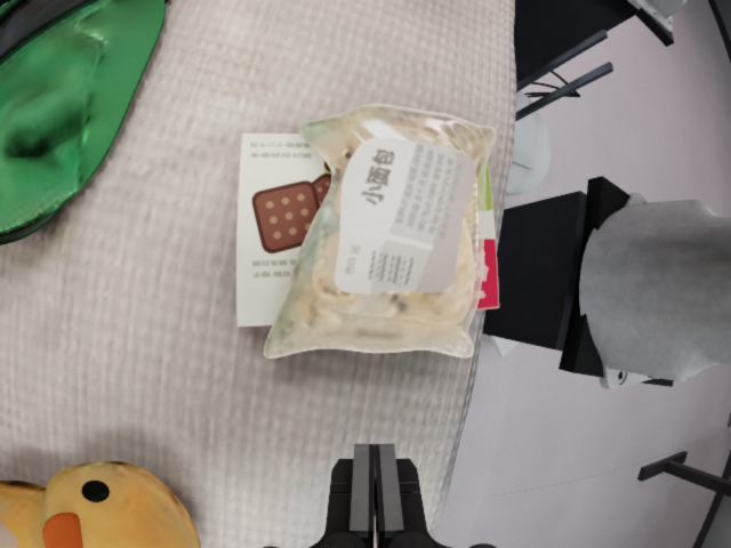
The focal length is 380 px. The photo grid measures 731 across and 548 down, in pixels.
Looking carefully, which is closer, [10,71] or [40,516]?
[40,516]

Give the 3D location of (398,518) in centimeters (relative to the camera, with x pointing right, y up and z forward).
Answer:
(0.9, -6.7, 8.8)

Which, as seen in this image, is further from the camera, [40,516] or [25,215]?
[25,215]

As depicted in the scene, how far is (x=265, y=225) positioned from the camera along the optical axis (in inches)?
7.26

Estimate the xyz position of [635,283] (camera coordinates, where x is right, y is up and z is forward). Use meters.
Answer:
(0.198, -0.007, 0.227)

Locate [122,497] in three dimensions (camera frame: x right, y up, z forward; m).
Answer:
(-0.119, -0.109, 0.135)

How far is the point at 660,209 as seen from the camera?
0.242m

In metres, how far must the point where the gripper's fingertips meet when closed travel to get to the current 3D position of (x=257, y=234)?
0.125

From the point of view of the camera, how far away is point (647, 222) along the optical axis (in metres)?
0.241

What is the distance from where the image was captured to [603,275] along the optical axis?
253 millimetres

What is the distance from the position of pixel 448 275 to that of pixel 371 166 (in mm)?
60

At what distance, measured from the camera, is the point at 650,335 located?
0.721 ft

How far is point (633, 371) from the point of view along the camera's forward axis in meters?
0.246

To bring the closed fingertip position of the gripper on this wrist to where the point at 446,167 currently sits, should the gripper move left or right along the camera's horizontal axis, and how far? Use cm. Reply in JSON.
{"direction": "right", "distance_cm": 3.4}

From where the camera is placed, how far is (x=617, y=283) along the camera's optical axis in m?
0.241

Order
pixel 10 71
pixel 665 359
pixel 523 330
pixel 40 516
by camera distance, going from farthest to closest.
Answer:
pixel 523 330 > pixel 665 359 > pixel 10 71 > pixel 40 516

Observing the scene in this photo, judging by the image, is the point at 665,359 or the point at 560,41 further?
the point at 560,41

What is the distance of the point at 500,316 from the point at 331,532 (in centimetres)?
31.1

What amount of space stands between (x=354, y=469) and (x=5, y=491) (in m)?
0.212

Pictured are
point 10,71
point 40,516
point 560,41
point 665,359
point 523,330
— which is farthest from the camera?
point 560,41

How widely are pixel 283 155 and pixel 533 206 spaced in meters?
0.267

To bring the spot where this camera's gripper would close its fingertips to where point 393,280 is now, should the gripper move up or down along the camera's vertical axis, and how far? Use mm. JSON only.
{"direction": "up", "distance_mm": 66}

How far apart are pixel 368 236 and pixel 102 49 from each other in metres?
0.206

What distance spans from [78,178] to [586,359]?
0.381 m

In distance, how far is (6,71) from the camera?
13.8 cm

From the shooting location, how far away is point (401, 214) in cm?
16.0

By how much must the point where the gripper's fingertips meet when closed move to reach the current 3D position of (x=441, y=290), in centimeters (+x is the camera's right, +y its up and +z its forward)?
(3.2, 6.1, 5.3)
